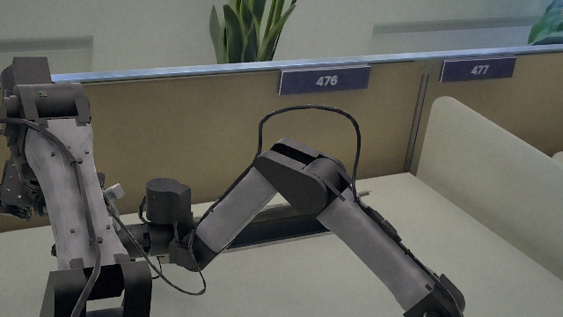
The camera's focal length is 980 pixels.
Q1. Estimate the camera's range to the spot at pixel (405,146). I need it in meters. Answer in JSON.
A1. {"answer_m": 2.24}

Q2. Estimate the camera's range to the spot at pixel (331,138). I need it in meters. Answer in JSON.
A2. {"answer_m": 2.11}

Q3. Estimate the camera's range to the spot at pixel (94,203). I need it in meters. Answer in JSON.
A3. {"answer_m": 0.93}

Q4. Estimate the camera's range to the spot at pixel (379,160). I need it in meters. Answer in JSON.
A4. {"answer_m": 2.21}

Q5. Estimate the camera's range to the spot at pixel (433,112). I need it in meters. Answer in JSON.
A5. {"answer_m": 2.16}

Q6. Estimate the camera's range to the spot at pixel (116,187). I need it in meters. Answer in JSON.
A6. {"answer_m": 1.58}

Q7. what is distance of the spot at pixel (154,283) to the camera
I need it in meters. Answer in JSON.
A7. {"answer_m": 1.67}

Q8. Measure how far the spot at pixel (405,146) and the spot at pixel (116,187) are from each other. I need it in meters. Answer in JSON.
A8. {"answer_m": 0.86}

